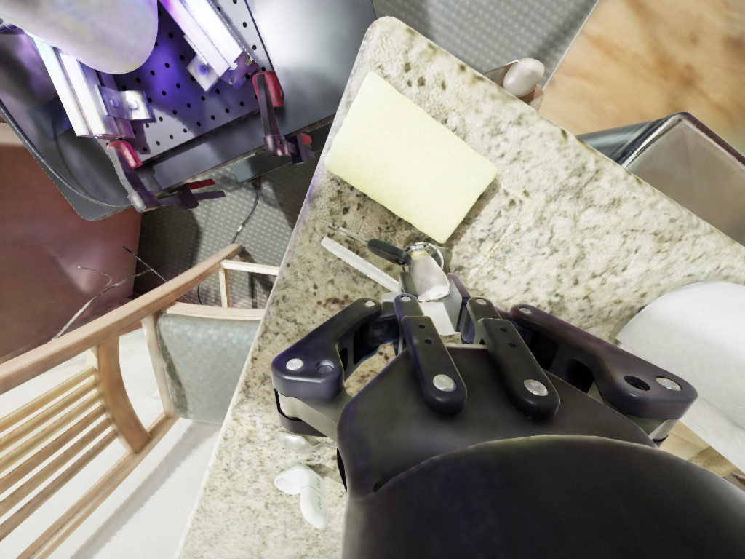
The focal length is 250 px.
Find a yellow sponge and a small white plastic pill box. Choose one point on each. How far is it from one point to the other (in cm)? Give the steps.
Yellow sponge: at (389, 171), depth ≈ 18.5 cm
Small white plastic pill box: at (317, 511), depth ≈ 29.3 cm
Gap across the image ≈ 36.2 cm
Depth gap = 29.3 − 18.5 = 10.8 cm
Total distance = √(gap across the image² + depth gap²) = √(36.2² + 10.8²) = 37.8 cm
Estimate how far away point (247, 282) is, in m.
1.312
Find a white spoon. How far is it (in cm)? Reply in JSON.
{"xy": [367, 269], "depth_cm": 23.5}
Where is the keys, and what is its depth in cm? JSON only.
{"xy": [425, 266], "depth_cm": 16.4}
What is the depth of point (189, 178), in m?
0.425
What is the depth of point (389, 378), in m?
0.079
